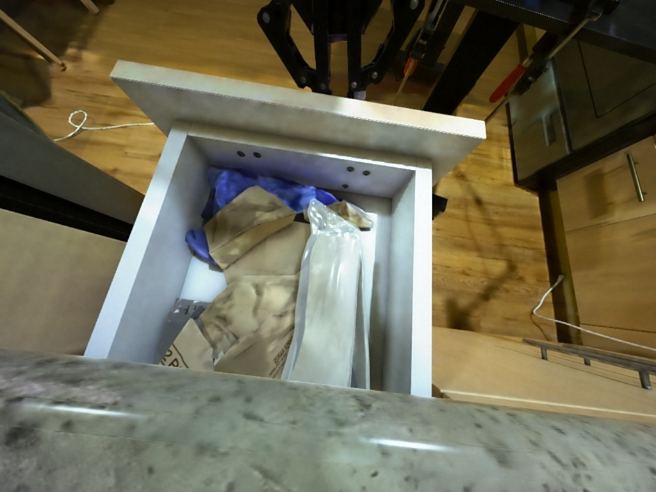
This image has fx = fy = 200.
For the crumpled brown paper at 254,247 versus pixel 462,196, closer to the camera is the crumpled brown paper at 254,247.
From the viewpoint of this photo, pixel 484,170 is 113.2cm away.
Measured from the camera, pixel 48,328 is 13.9cm away.
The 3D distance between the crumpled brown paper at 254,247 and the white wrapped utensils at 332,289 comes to 9.2cm.
